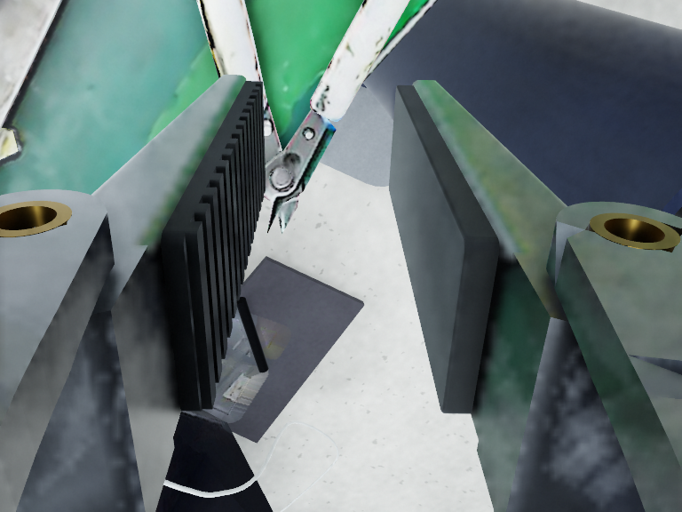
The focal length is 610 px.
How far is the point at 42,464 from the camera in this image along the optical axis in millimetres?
46

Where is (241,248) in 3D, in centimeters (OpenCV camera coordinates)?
(-1.3, -0.1, 8.3)

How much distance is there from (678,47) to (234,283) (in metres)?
0.317

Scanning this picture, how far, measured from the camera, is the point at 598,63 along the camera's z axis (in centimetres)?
32.9

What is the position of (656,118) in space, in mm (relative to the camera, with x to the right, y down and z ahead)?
(140, -61, 272)

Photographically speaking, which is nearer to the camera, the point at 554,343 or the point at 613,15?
the point at 554,343

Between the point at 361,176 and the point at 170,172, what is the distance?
0.983m

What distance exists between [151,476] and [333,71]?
0.167 m

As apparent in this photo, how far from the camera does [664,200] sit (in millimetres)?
246

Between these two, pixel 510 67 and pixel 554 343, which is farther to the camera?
pixel 510 67

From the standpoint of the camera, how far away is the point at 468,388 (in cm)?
6.1

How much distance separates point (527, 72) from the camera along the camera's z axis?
0.371m

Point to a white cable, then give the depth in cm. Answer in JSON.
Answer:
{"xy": [251, 480], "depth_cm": 68.6}

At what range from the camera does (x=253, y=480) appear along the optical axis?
689 mm

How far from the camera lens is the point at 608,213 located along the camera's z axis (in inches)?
1.80

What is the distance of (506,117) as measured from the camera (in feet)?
1.208

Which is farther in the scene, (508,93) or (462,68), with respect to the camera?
(462,68)

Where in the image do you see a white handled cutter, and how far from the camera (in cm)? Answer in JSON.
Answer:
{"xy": [365, 51], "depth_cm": 19.5}
